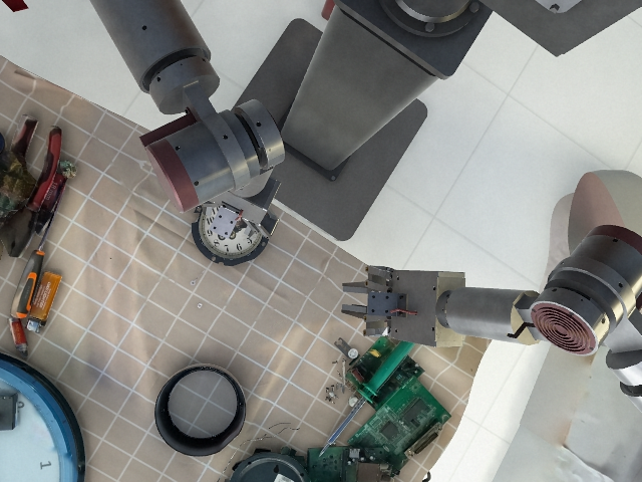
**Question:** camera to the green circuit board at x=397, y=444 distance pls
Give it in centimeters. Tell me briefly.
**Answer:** 95.4 cm from the camera.

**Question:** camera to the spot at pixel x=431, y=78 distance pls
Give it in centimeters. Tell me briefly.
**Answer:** 72.7 cm from the camera.

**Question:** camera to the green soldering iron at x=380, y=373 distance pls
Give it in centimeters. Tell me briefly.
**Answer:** 93.9 cm from the camera.

